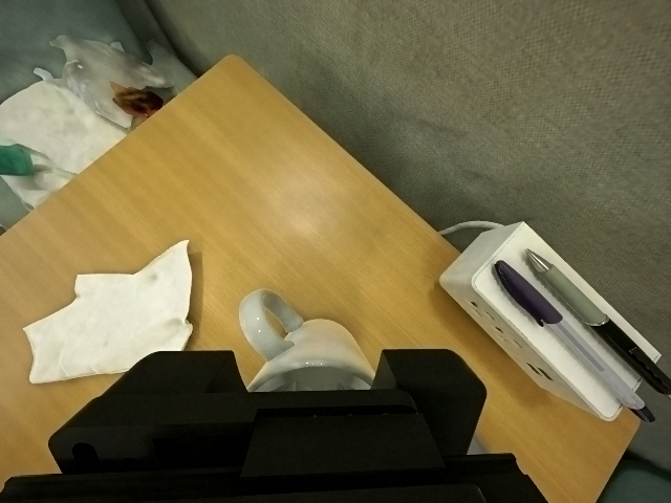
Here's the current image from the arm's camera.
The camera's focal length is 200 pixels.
**Question:** How far is the black pen at column 555, row 278 located from the purple pen at column 608, row 376, in centimeters? Roughly is fine. Digits only.
**Answer:** 7

**Question:** Which one is less deep in the scene, the plastic bag at column 89, row 62 or the purple pen at column 608, row 376?
**Answer:** purple pen

**Question:** Is the black pen at column 555, row 278 farther from the camera than the white crumpled sheet at column 98, row 315?
**Answer:** No

